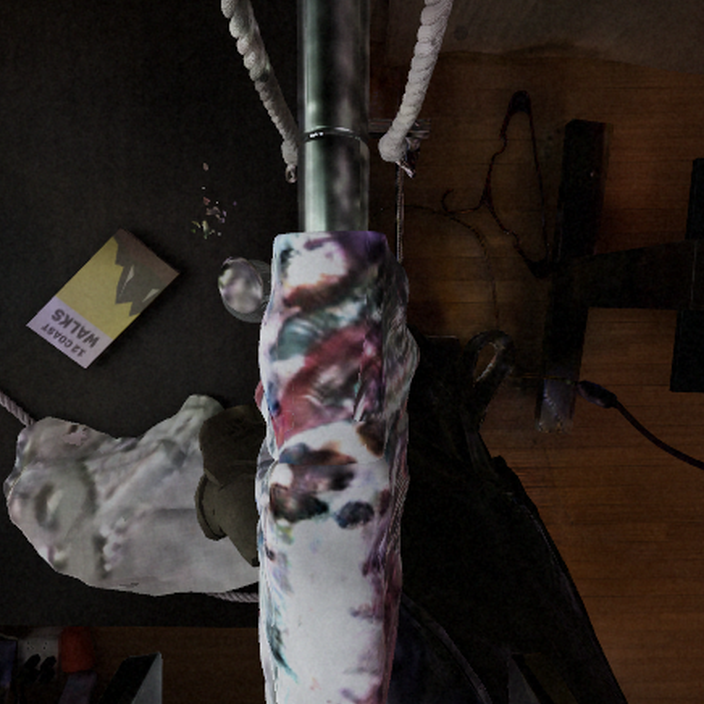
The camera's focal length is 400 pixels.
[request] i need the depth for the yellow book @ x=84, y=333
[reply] 50.3 cm.
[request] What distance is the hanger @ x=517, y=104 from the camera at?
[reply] 94.3 cm.
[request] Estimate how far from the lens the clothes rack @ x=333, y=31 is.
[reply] 10.9 cm.
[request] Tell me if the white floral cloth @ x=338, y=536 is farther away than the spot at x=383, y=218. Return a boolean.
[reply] False
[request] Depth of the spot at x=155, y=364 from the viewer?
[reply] 53.1 cm.
